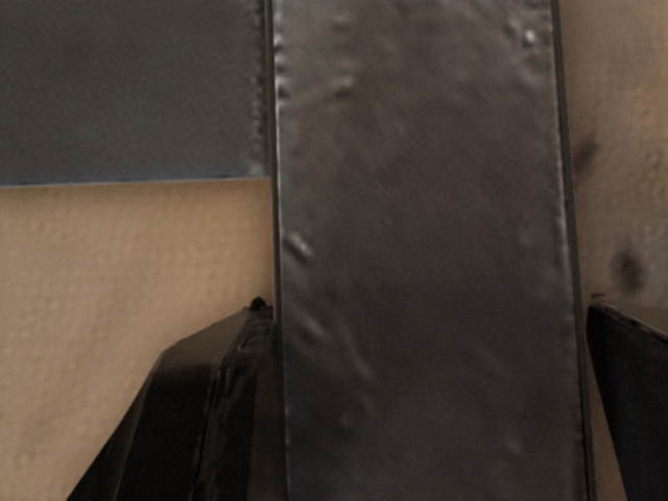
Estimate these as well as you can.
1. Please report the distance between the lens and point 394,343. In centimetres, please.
9.2 centimetres
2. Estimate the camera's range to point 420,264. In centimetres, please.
9.3 centimetres
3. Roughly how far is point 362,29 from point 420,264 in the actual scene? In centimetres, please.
3.0 centimetres
